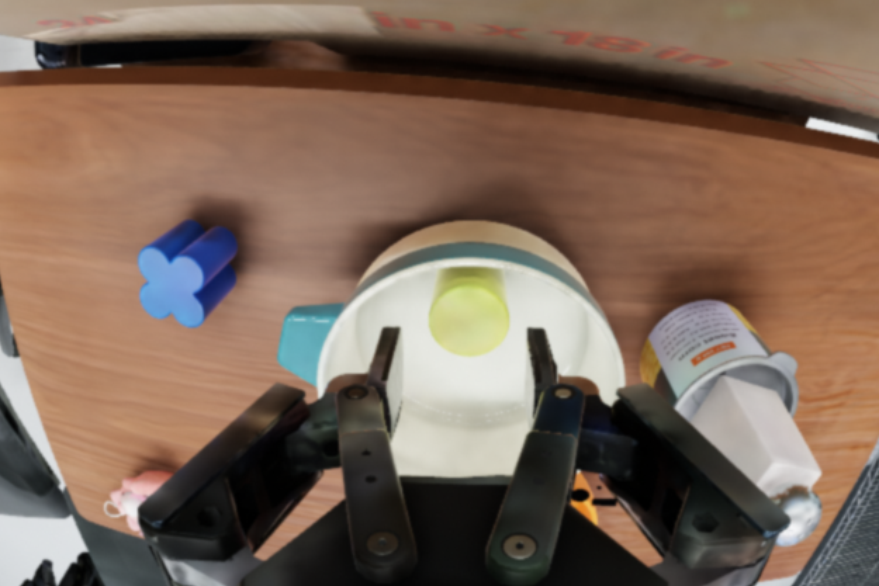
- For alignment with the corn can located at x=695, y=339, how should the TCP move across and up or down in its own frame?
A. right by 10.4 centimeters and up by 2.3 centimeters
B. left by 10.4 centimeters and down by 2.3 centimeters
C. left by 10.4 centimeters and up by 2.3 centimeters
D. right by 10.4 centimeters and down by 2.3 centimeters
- D
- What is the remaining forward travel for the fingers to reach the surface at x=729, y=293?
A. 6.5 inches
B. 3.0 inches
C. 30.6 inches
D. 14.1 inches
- B
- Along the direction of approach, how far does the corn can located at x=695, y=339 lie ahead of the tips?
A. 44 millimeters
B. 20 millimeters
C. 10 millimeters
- A
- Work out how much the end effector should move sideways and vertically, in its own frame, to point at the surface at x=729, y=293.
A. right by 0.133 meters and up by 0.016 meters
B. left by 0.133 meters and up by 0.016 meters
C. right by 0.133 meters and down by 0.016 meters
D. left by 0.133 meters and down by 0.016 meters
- C
